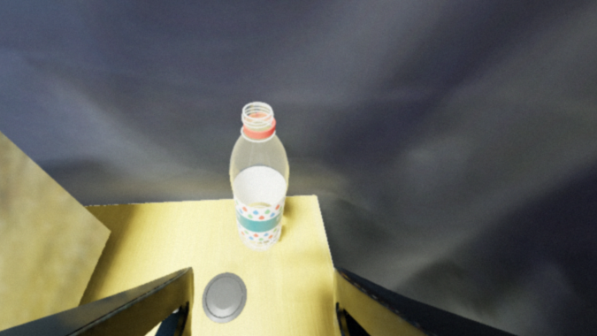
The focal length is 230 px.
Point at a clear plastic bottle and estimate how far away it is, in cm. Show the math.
Pixel: (255, 193)
Opposite edges: (229, 176), (288, 176)
Apparent size = 288 − 229 = 59 px
Physical size ≈ 6.0 cm
Distance = focal length × physical size ÷ apparent size = 230 × 6.0 ÷ 59 = 23.4 cm
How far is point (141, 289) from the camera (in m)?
0.060
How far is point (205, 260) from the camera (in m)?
0.331
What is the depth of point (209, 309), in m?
0.288
